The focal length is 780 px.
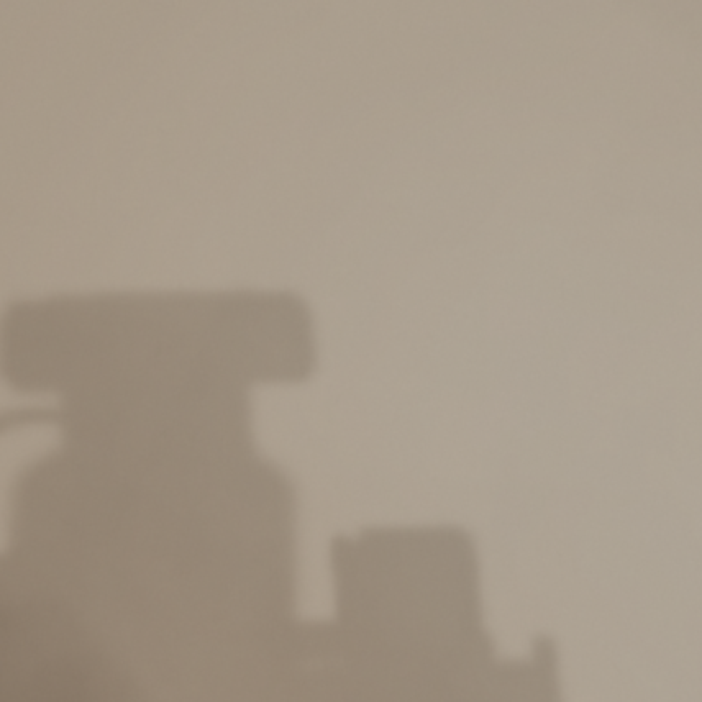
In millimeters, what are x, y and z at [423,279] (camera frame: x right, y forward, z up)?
(20, 225, 20)

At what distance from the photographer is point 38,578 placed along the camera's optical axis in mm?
186

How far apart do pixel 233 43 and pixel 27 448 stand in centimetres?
13.9

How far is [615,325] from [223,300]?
0.110 m

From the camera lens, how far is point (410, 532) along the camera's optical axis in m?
0.203

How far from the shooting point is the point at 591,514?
212 millimetres

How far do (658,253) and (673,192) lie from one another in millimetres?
21

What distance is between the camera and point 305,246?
0.224 m

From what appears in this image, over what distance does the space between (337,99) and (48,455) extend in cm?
13.6

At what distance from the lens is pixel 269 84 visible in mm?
238

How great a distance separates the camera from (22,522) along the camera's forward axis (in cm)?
18.9

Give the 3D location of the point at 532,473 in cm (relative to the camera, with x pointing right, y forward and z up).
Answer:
(4.7, 21.3, -3.2)

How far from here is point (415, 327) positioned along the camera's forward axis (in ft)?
0.724

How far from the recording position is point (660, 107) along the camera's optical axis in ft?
0.833

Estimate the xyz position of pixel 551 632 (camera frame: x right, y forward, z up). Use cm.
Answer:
(4.9, 20.1, -7.0)

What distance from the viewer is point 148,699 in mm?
182

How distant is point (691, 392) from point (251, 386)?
0.120 meters

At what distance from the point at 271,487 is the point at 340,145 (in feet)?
0.344
